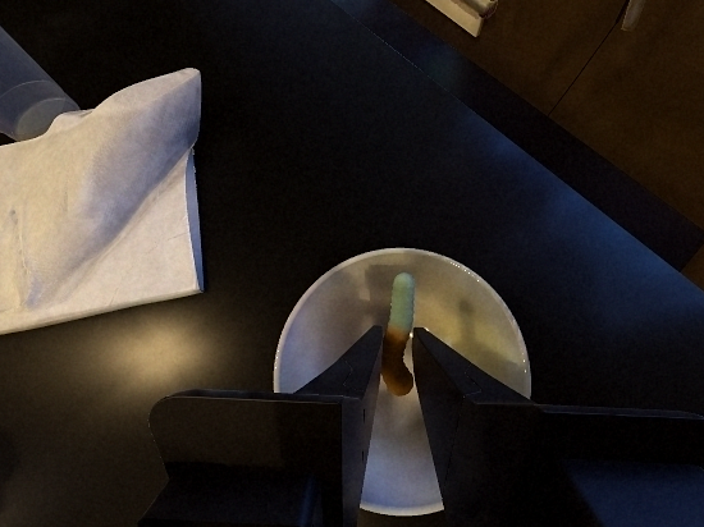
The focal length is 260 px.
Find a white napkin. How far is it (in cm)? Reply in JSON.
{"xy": [104, 246], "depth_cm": 18.7}
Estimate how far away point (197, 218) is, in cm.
20.3
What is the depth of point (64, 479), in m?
0.157
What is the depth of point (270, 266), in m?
0.195
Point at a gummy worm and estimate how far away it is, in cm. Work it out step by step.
Position in the image: (403, 298)
Edge pixels: (396, 396), (399, 275)
Apparent size = √((399 − 396)² + (396 − 275)²) = 121 px
Actual size ≈ 5.0 cm
Distance = focal length × actual size ÷ apparent size = 260 × 5.0 ÷ 121 = 10.7 cm
